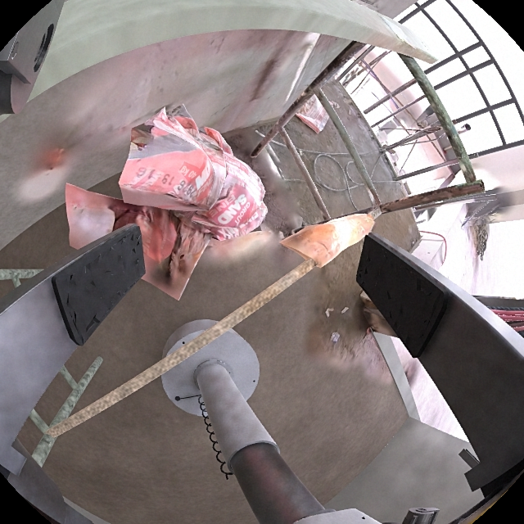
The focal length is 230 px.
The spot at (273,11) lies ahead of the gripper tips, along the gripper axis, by 16.8 cm.
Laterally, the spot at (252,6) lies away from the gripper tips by 0.3 cm left.
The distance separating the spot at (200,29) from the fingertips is 25.8 cm.
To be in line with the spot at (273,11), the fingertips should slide 2.1 cm right.
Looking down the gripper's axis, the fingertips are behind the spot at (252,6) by 14.9 cm.
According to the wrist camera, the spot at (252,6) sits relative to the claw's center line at 23.6 cm up.
